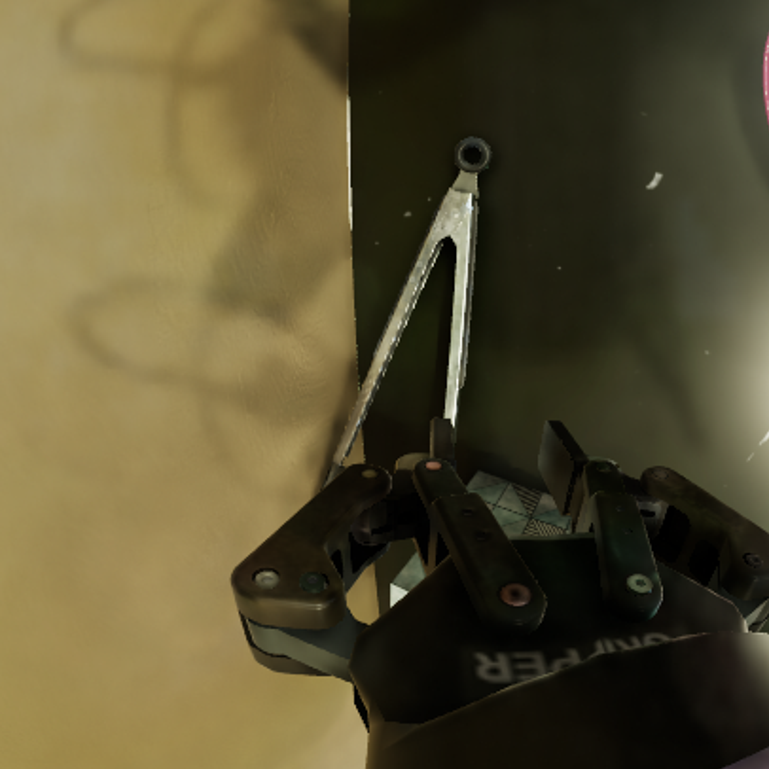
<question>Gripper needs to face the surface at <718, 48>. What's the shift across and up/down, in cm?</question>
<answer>Just 13.7 centimeters to the right and 20.9 centimeters up.</answer>
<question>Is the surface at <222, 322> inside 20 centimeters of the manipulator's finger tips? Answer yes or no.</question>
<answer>yes</answer>
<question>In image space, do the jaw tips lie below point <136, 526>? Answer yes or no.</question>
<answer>No.</answer>
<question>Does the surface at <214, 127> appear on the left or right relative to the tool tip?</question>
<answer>Left, judging by the image.</answer>
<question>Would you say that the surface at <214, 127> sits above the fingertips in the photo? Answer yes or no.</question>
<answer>Yes.</answer>
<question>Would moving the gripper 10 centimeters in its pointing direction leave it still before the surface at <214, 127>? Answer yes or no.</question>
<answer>no</answer>
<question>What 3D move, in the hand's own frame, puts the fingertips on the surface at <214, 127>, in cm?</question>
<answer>The hand-frame displacement from the fingertips to the surface at <214, 127> is 14.3 centimeters to the left, 14.9 centimeters up and 6.5 centimeters forward.</answer>
